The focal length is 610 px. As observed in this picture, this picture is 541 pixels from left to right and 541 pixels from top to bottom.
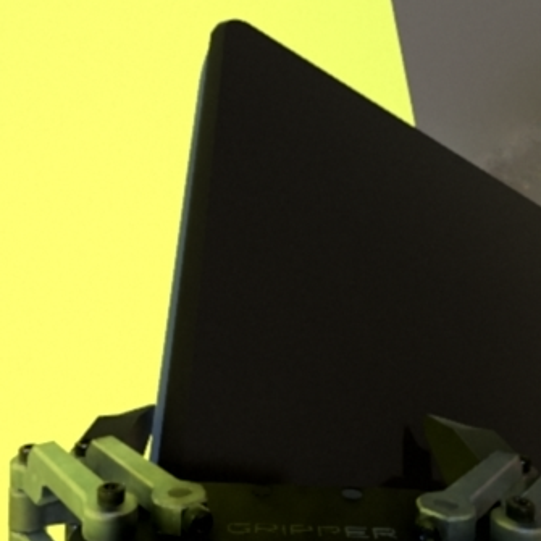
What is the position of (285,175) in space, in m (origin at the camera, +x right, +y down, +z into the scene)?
(0.007, -0.044, 0.276)

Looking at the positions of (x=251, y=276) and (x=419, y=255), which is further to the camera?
(x=419, y=255)

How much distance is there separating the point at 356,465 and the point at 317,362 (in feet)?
0.126

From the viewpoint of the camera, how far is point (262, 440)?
0.667 feet

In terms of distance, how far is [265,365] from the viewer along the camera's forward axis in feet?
0.716

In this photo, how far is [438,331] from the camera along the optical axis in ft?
0.959

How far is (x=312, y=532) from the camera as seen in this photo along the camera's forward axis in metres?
0.123

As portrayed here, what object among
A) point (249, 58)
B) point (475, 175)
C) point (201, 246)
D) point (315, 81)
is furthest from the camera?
point (475, 175)

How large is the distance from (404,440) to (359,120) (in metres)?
0.181

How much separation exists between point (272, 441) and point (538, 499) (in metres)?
0.095

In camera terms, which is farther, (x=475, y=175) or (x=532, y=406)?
(x=475, y=175)

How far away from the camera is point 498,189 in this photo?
1.355 ft

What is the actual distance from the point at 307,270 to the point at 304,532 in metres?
0.142

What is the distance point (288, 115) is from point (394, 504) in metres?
0.210

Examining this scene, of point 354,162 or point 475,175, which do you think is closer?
point 354,162

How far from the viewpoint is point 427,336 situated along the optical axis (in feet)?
0.935

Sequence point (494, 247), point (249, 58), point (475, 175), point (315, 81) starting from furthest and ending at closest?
point (475, 175) → point (494, 247) → point (315, 81) → point (249, 58)

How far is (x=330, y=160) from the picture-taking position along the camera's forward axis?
304 millimetres

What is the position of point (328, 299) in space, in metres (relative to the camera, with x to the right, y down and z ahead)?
(0.024, 0.011, 0.255)

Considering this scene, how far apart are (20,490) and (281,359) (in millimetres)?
101

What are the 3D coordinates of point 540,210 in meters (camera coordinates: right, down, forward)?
(0.194, -0.045, 0.440)

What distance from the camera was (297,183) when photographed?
0.916ft

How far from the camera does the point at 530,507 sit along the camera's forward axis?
0.383 ft
